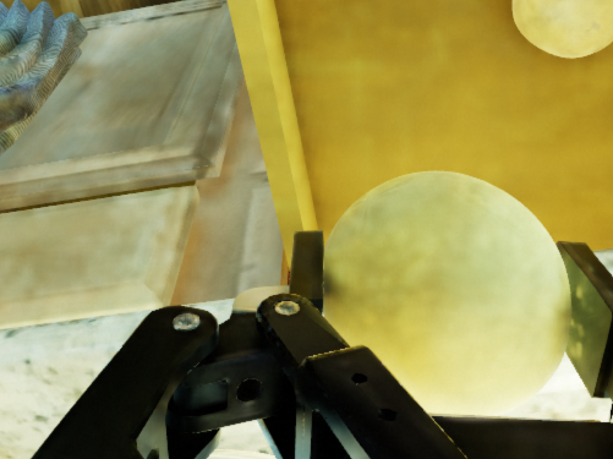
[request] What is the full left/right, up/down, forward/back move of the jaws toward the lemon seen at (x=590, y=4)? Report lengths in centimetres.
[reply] right 10.5 / up 5.0 / forward 19.3
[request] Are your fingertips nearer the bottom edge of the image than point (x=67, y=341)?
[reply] no
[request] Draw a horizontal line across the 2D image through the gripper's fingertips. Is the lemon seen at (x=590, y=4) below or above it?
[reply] above
